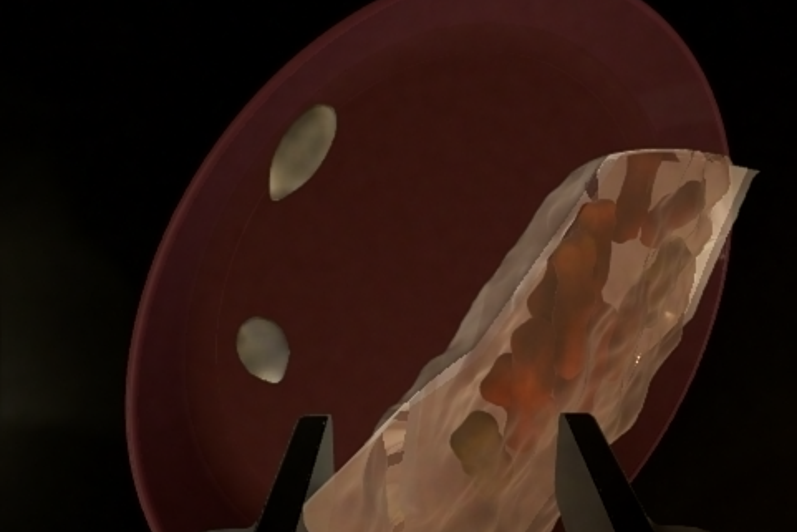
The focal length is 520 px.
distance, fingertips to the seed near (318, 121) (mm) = 77
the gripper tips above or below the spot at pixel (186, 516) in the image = above
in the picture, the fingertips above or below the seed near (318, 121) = below
